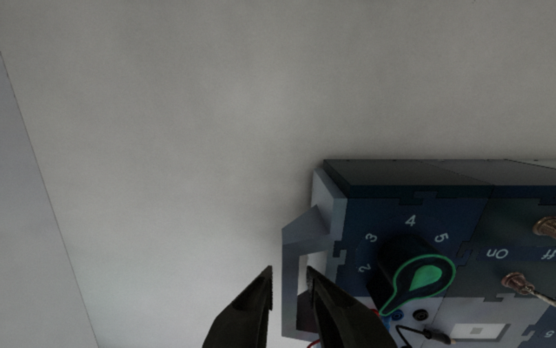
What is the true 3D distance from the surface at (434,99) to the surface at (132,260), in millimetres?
approximately 433 mm
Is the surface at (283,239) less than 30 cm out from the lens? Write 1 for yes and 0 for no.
1
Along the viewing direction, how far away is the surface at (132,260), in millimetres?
approximately 243 mm
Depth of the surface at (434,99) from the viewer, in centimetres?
approximately 17.0 cm
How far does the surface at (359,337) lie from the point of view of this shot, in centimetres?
approximately 7.2 cm
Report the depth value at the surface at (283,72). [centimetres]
approximately 16.3 cm
